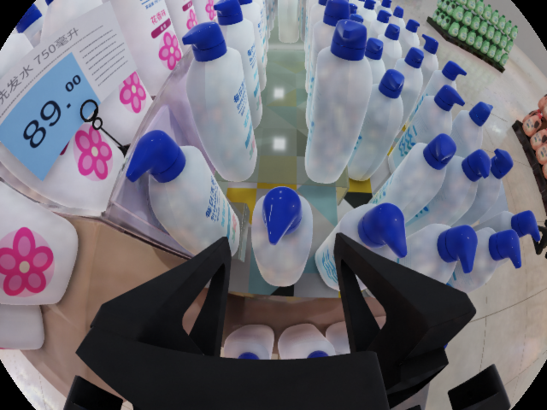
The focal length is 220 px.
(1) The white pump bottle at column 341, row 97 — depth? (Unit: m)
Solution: 0.19 meters
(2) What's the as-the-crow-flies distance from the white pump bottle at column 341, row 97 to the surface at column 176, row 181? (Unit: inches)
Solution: 7 inches
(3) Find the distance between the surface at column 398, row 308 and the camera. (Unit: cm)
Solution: 5 centimeters
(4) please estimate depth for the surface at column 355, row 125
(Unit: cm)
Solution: 21 centimeters
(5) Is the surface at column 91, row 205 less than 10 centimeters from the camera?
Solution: no
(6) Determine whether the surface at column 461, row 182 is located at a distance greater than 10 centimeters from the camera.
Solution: yes
